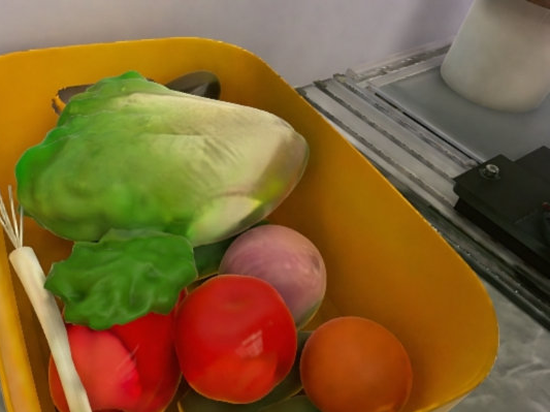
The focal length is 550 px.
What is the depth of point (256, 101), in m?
0.418
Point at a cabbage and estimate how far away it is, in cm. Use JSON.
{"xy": [172, 156], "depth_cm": 30.7}
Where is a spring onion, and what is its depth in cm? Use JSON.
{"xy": [73, 387], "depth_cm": 25.9}
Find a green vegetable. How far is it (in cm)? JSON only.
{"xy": [99, 294], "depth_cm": 27.5}
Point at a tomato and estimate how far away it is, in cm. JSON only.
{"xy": [232, 362], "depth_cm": 25.7}
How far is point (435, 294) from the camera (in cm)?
28.1
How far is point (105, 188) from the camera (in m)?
0.298
